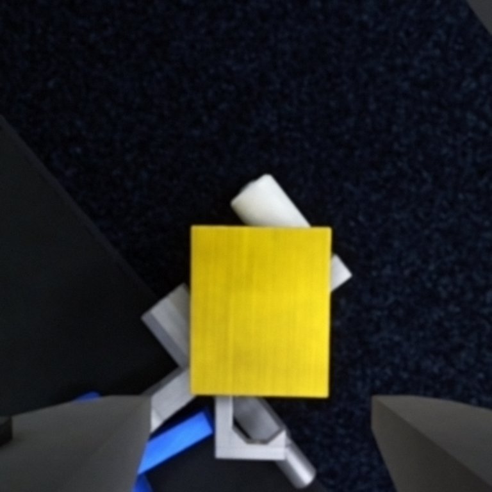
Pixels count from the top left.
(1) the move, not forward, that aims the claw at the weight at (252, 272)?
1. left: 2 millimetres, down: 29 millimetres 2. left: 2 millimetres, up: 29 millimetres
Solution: 2. left: 2 millimetres, up: 29 millimetres
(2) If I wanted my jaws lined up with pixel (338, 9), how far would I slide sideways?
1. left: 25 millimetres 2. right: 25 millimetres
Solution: 2. right: 25 millimetres
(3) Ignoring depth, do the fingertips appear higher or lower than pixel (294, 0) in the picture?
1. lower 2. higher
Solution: 1. lower
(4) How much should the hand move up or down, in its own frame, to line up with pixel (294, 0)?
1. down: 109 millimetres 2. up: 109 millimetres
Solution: 2. up: 109 millimetres
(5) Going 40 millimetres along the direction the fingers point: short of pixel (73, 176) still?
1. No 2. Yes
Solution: 2. Yes
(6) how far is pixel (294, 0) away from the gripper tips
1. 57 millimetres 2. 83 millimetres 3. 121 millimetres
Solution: 3. 121 millimetres
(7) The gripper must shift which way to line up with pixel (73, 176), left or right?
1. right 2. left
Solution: 2. left
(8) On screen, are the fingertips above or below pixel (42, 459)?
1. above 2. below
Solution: 1. above
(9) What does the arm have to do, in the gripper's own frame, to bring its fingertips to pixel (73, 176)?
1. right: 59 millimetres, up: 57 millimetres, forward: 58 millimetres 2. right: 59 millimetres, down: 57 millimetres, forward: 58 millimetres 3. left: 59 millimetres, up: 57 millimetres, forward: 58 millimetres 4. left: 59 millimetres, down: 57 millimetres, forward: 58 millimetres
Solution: 3. left: 59 millimetres, up: 57 millimetres, forward: 58 millimetres
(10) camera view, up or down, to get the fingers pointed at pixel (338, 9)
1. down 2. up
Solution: 2. up
